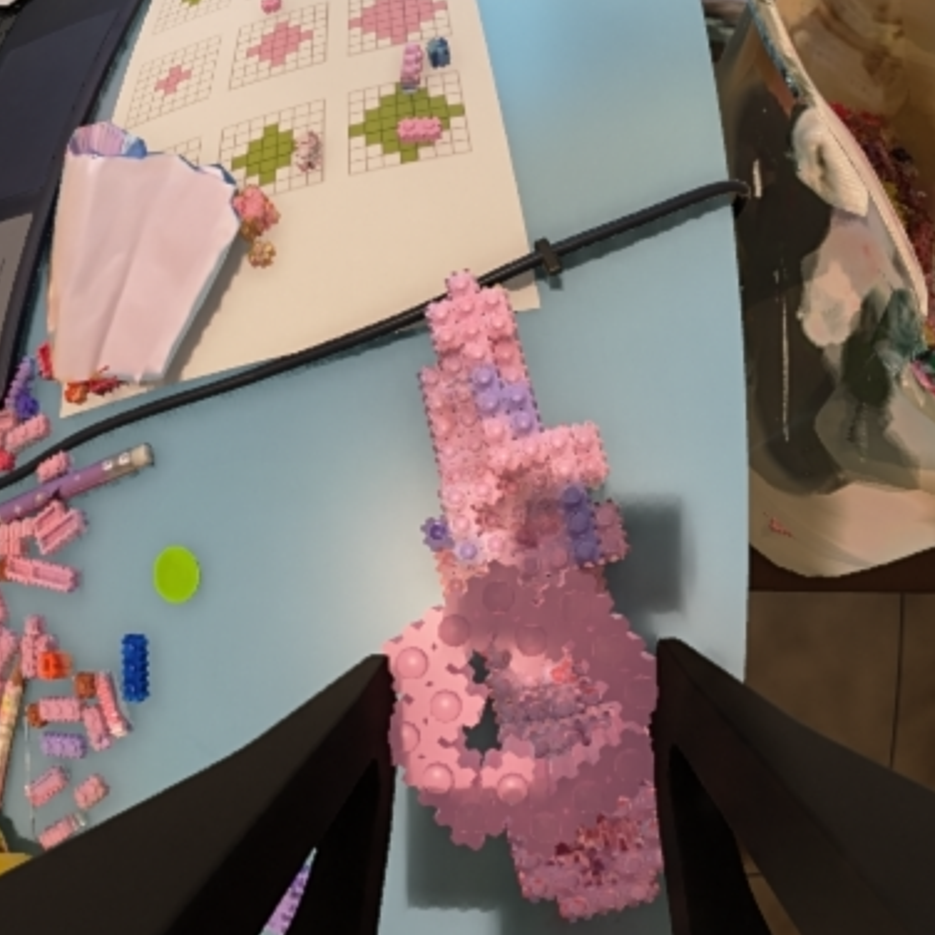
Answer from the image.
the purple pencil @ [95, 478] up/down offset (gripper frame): 1.5 cm down
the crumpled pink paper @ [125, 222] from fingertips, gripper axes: 15.2 cm left, 7.4 cm up, 16.2 cm forward
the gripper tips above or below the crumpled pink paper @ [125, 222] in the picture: below
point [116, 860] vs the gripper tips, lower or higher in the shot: lower
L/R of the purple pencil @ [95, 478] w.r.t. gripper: left
